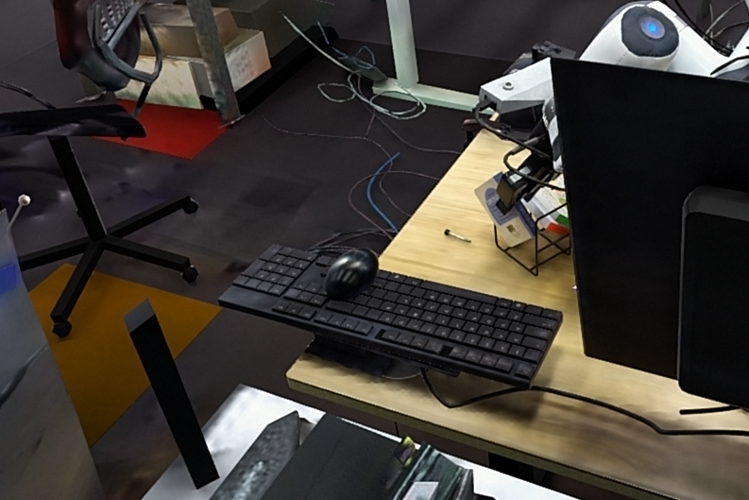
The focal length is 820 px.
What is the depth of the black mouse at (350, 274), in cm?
110.2
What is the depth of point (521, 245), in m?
1.224
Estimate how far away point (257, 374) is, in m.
2.055
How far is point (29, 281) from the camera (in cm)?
242.0
